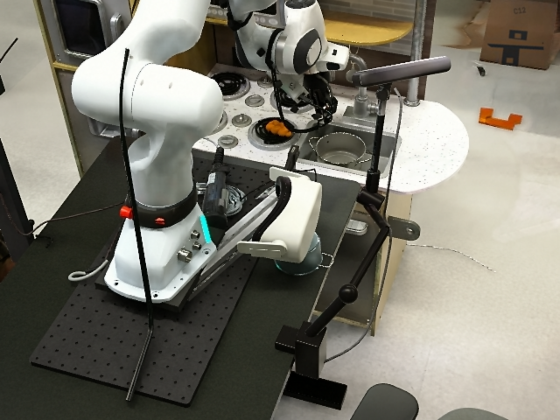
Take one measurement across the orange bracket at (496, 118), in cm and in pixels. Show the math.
Actual size ≈ 15.5 cm
Edges: (479, 114), (520, 124)
Size in pixels = √((520 - 479)² + (124 - 114)²) = 42 px
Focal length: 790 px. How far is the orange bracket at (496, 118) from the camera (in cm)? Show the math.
Distance from the camera = focal length · actual size / size in pixels = 790 · 15.5 / 42 = 291.5 cm
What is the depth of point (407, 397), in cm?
125.5
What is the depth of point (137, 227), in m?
1.310
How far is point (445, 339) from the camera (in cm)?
227.2
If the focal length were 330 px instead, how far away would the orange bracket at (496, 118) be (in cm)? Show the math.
Distance from the camera = focal length · actual size / size in pixels = 330 · 15.5 / 42 = 121.8 cm
